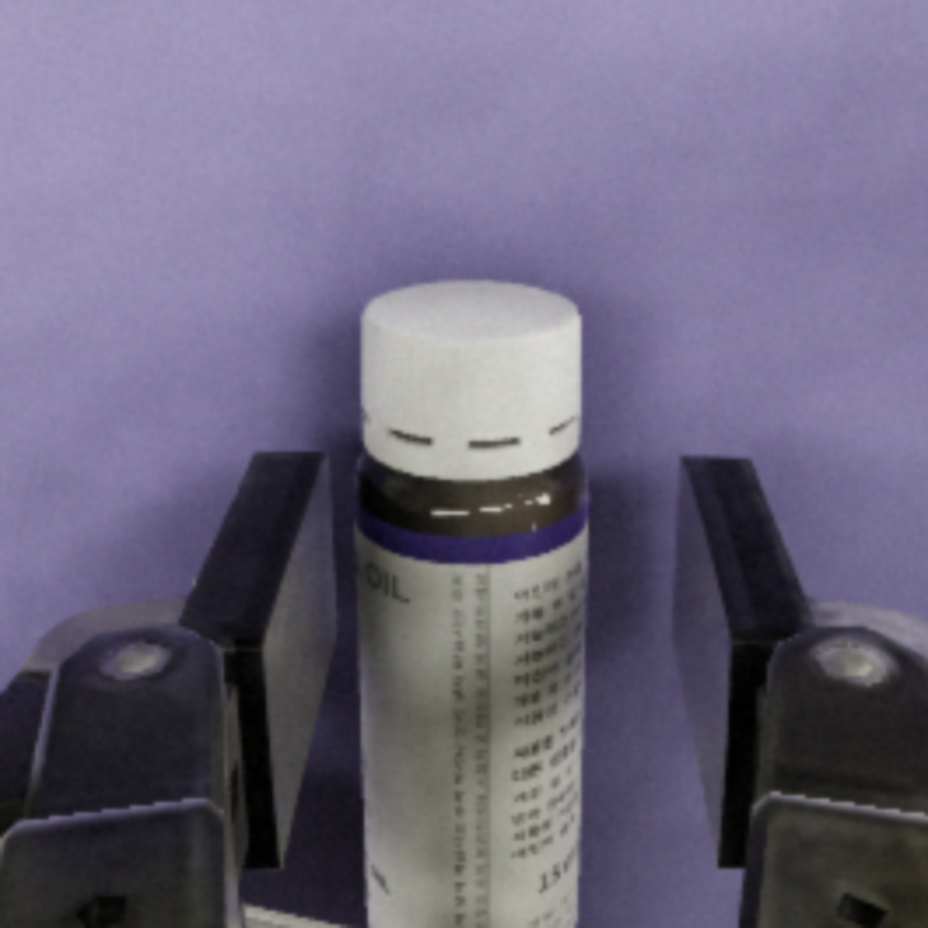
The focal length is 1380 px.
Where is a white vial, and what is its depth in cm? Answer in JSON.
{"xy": [456, 607], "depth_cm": 13.1}
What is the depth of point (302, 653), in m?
0.12
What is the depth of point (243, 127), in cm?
14.1
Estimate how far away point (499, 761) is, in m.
0.14
